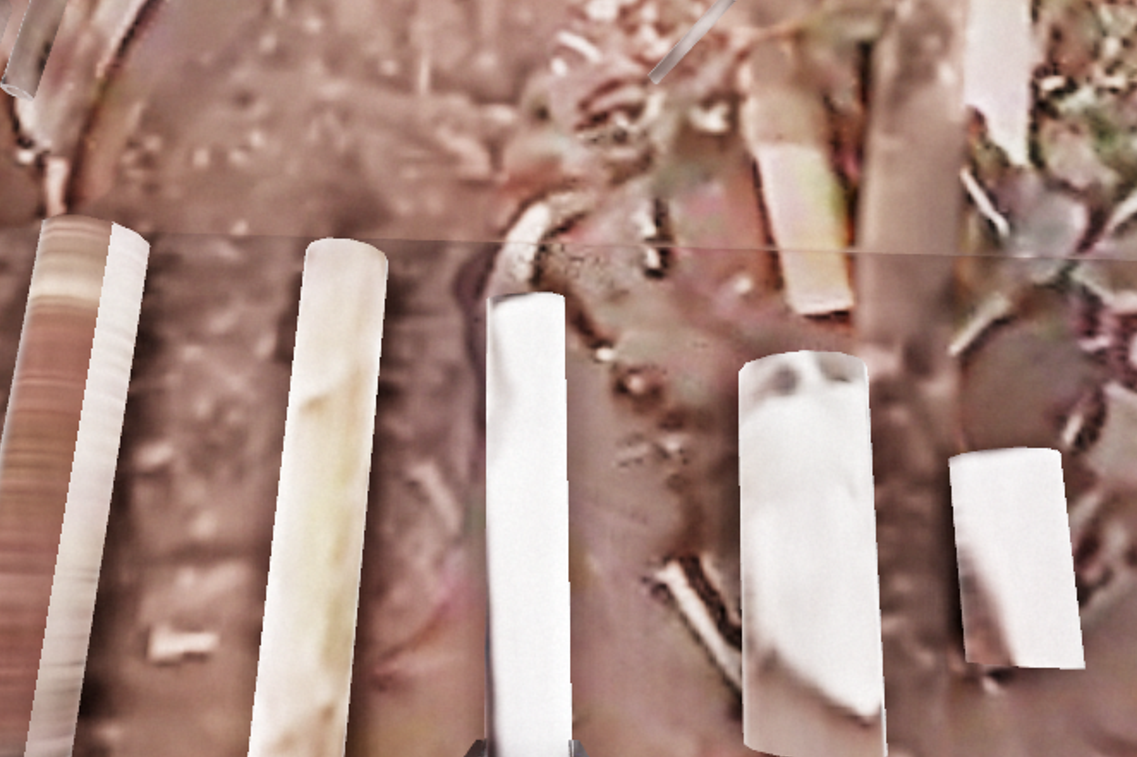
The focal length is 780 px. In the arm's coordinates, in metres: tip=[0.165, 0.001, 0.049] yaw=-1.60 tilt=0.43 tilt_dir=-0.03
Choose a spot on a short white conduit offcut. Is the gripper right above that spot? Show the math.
Short white conduit offcut: pixel (799, 519)
Going straight down, the gripper lands at: (531, 726)
Offset right in the picture ≈ 0.053 m
Offset up in the picture ≈ 0.042 m
Picture right, in the arm's axes = (cos(yaw), sin(yaw)) = (cos(-1.60), sin(-1.60)) = (-0.029, -1.000)
Picture up, in the arm's axes = (-sin(yaw), cos(yaw)) = (1.000, -0.029)
Move = offset right × picture right + offset up × picture up = 0.053 × (-0.029, -1.000) + 0.042 × (1.000, -0.029) = (0.040, -0.054) m
New position = tip + move = (0.165, 0.001) + (0.040, -0.054) = (0.205, -0.053) m
Length of the move = √(0.040² + (-0.054)²) = 0.067 m
Lined up (within 0.02 m)? 0.067 ≥ 0.02, so no
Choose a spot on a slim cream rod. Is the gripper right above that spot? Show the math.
Slim cream rod: pixel (322, 381)
Going straight down, the gripper lands at: (531, 726)
Offset right in the picture ≈ -0.044 m
Offset up in the picture ≈ 0.072 m
Picture right, in the arm's axes = (cos(yaw), sin(yaw)) = (cos(-1.60), sin(-1.60)) = (-0.029, -1.000)
Picture up, in the arm's axes = (-sin(yaw), cos(yaw)) = (1.000, -0.029)
Move = offset right × picture right + offset up × picture up = -0.044 × (-0.029, -1.000) + 0.072 × (1.000, -0.029) = (0.073, 0.042) m
New position = tip + move = (0.165, 0.001) + (0.073, 0.042) = (0.238, 0.043) m
Length of the move = √(0.073² + 0.042²) = 0.084 m
Lined up (within 0.02 m)? 0.084 ≥ 0.02, so no
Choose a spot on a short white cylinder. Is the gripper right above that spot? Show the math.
Short white cylinder: pixel (1003, 558)
Going straight down, the gripper lands at: (531, 726)
Offset right in the picture ≈ 0.095 m
Offset up in the picture ≈ 0.035 m
Picture right, in the arm's axes = (cos(yaw), sin(yaw)) = (cos(-1.60), sin(-1.60)) = (-0.029, -1.000)
Picture up, in the arm's axes = (-sin(yaw), cos(yaw)) = (1.000, -0.029)
Move = offset right × picture right + offset up × picture up = 0.095 × (-0.029, -1.000) + 0.035 × (1.000, -0.029) = (0.032, -0.096) m
New position = tip + move = (0.165, 0.001) + (0.032, -0.096) = (0.197, -0.095) m
Length of the move = √(0.032² + (-0.096)²) = 0.101 m
Lined up (within 0.02 m)? 0.101 ≥ 0.02, so no
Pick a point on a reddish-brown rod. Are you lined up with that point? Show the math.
Reddish-brown rod: pixel (64, 491)
Going straight down, the gripper lands at: (531, 726)
Offset right in the picture ≈ -0.094 m
Offset up in the picture ≈ 0.048 m
Picture right, in the arm's axes = (cos(yaw), sin(yaw)) = (cos(-1.60), sin(-1.60)) = (-0.029, -1.000)
Picture up, in the arm's axes = (-sin(yaw), cos(yaw)) = (1.000, -0.029)
Move = offset right × picture right + offset up × picture up = -0.094 × (-0.029, -1.000) + 0.048 × (1.000, -0.029) = (0.051, 0.093) m
New position = tip + move = (0.165, 0.001) + (0.051, 0.093) = (0.216, 0.094) m
Length of the move = √(0.051² + 0.093²) = 0.106 m
Lined up (within 0.02 m)? 0.106 ≥ 0.02, so no
